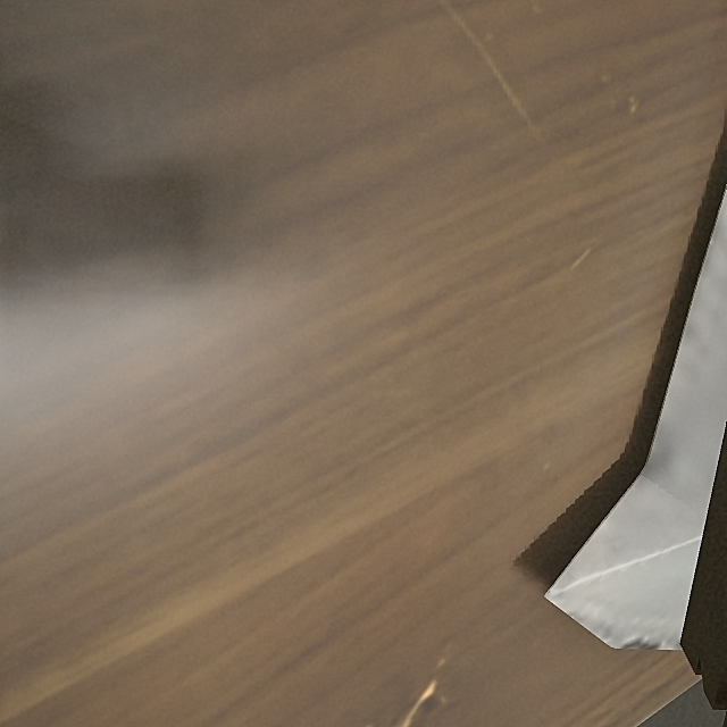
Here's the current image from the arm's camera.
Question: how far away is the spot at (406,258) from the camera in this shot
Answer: Around 18 centimetres.

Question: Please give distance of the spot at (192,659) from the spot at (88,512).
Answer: Around 4 centimetres.

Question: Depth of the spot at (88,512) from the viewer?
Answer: Around 16 centimetres.

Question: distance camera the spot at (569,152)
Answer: Around 19 centimetres.

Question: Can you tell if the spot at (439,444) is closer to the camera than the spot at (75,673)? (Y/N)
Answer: N.

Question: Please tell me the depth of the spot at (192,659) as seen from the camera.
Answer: Around 18 centimetres.

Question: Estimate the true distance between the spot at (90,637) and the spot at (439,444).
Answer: Around 8 centimetres.

